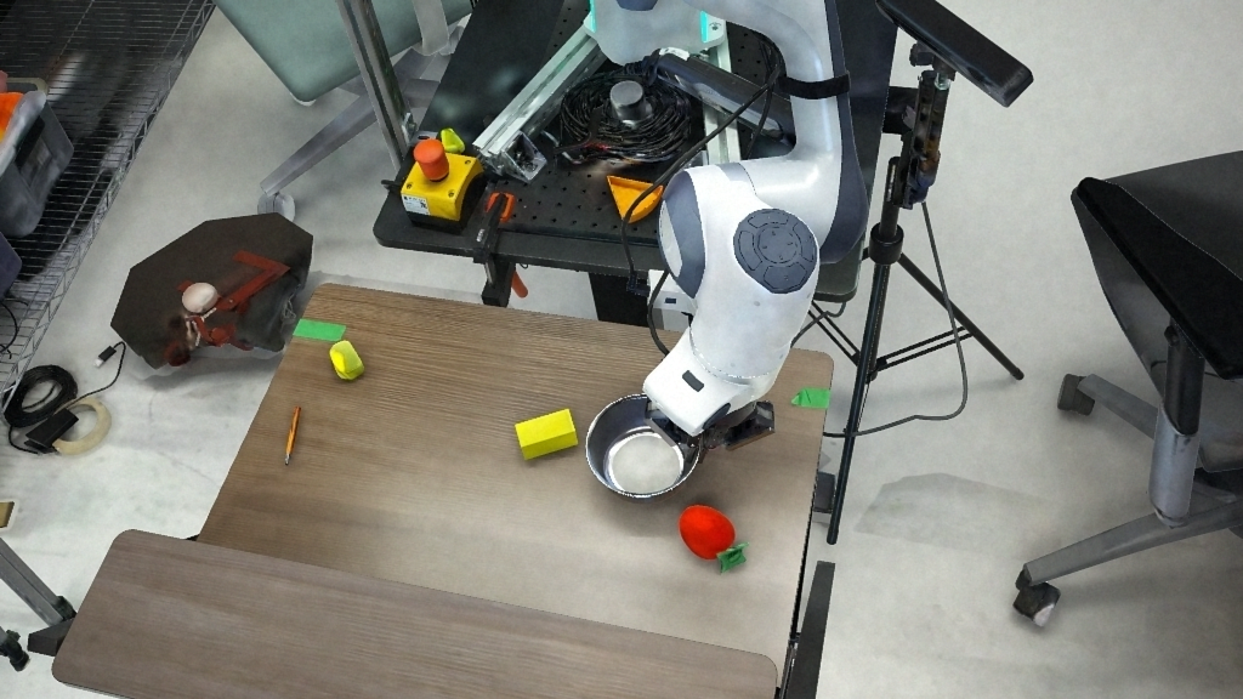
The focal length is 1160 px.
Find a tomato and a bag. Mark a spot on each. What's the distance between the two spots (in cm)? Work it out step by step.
Tomato: at (718, 535), depth ≈ 112.8 cm
Bag: at (245, 272), depth ≈ 211.4 cm
Difference across the image ≈ 84.5 cm
Depth difference = 211.4 - 112.8 = 98.6 cm
Straight-line distance = sqrt(difference across the image^2 + depth difference^2) = sqrt(84.5^2 + 98.6^2) = 129.9 cm
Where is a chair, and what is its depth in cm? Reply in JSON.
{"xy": [1167, 303], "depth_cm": 120.0}
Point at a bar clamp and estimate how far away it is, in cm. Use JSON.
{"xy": [501, 288], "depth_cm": 143.5}
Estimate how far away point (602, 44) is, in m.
1.485
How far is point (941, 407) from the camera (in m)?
2.027
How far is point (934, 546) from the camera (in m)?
1.886
